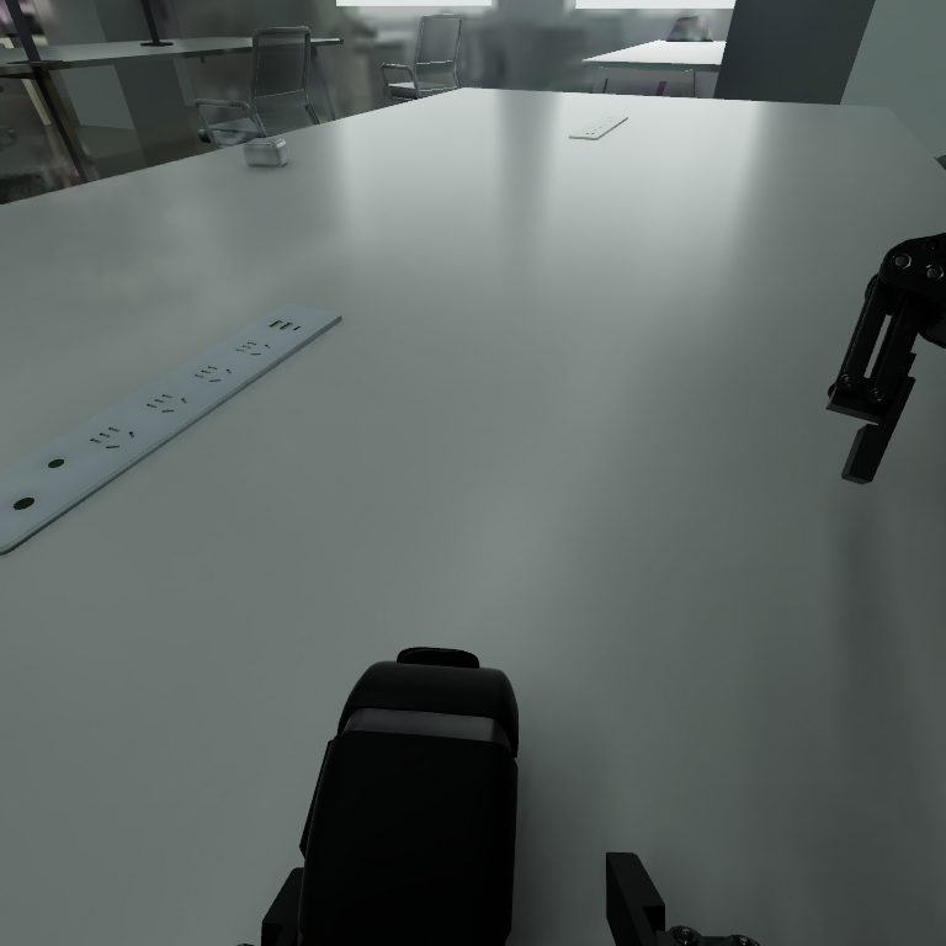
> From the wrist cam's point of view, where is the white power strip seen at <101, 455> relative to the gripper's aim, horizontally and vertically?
21.4 cm left, 12.7 cm up
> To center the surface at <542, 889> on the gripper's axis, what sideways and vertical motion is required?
2.3 cm right, 2.3 cm down
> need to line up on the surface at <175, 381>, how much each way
20.5 cm left, 18.6 cm up
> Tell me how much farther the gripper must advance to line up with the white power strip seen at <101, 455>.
around 18.6 cm
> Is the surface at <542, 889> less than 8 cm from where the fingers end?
yes
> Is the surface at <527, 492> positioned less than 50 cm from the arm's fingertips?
yes
